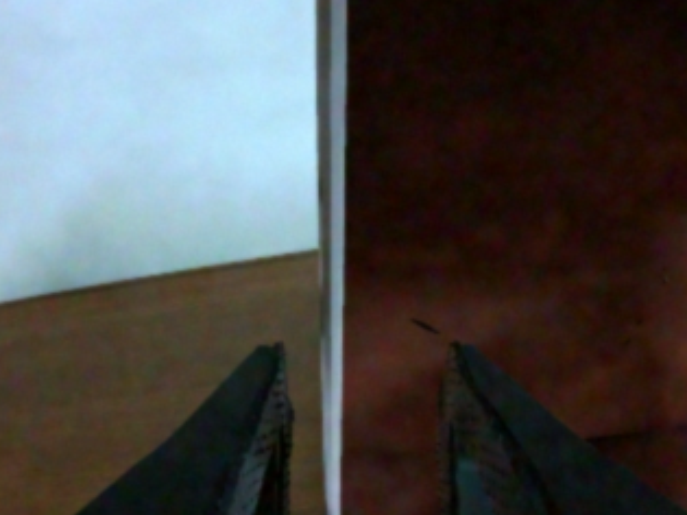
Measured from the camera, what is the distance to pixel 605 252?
5.81 inches

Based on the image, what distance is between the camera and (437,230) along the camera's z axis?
0.464 feet

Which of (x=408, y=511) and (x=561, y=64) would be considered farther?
(x=408, y=511)

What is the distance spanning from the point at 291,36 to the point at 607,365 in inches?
7.19

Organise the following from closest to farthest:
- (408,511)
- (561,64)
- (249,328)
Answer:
1. (561,64)
2. (408,511)
3. (249,328)

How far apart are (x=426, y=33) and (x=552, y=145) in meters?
0.041

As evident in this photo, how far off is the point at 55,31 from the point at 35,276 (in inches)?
5.11

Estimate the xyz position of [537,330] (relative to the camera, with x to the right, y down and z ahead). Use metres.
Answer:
(0.060, 0.022, 0.165)

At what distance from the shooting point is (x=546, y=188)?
13.5 centimetres

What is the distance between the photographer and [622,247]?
0.147 m

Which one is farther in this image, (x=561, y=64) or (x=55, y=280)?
(x=55, y=280)

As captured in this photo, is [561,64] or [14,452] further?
[14,452]

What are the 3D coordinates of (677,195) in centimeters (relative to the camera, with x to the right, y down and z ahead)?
(9.1, -1.9, 13.6)

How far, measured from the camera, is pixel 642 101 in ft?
0.393

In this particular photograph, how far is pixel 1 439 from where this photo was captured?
20.1cm

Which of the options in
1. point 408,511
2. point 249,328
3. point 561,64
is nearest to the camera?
point 561,64

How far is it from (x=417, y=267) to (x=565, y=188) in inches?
1.73

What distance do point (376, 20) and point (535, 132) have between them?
45mm

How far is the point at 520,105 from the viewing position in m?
0.121

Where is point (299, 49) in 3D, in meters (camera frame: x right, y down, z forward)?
(-0.019, -0.092, 0.237)

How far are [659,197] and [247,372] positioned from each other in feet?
0.405

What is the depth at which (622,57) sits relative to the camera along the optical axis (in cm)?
11.3

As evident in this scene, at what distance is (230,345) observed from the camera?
248 mm
